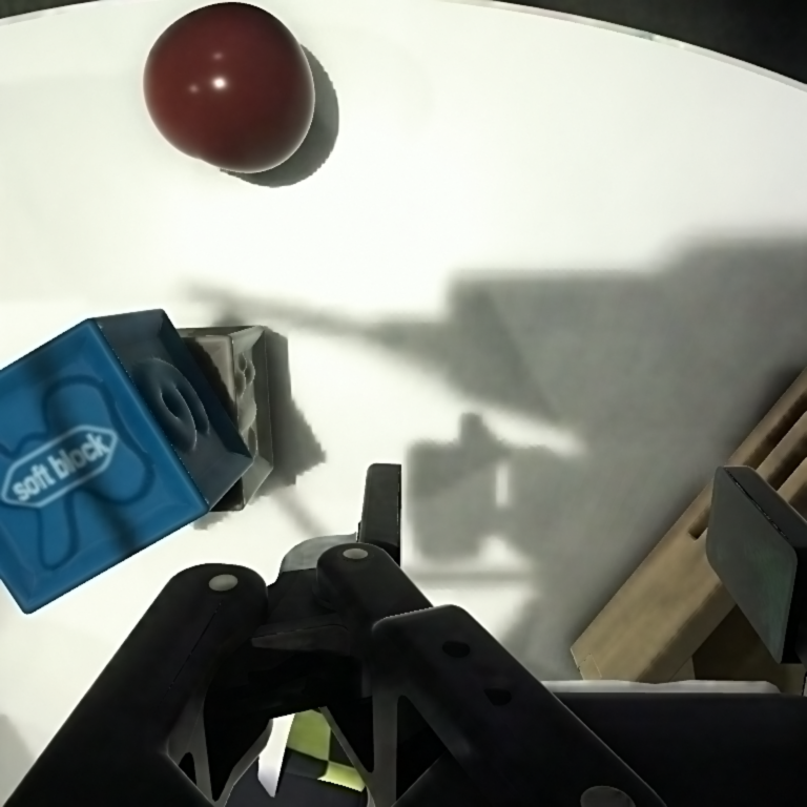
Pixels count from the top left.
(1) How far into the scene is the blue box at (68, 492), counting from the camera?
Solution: 7.8 inches
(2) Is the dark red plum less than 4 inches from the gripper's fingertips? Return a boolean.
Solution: false
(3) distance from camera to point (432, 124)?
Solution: 11.2 inches
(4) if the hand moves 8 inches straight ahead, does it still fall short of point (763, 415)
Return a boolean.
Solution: false
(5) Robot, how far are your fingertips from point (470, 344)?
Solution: 5.1 inches
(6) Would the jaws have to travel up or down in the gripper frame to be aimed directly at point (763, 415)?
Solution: down
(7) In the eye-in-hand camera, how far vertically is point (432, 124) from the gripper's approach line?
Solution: 3.0 inches up
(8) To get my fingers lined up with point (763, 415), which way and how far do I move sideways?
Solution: 3.9 inches to the right
